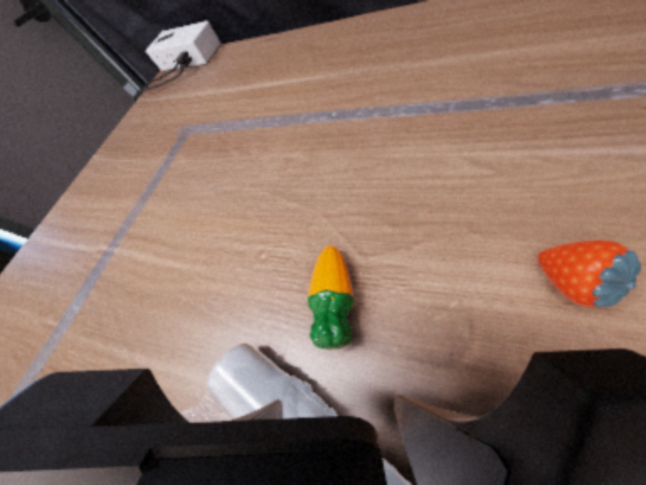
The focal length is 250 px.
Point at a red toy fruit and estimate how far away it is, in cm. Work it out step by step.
Location: (579, 277)
Endpoints: (588, 241), (588, 306)
Size in the image = 306 - 241 = 65 px
Real size ~ 4.3 cm
Depth = focal length * real size / size in the image = 250 * 4.3 / 65 = 16.5 cm
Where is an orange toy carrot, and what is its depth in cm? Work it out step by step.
Location: (327, 273)
Endpoints: (331, 245), (331, 349)
Size in the image = 349 - 245 = 104 px
Real size ~ 8.9 cm
Depth = focal length * real size / size in the image = 250 * 8.9 / 104 = 21.4 cm
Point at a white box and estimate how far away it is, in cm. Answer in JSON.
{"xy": [194, 41], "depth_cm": 49.5}
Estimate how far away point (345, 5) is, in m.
0.450
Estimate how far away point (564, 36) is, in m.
0.306
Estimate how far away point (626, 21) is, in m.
0.292
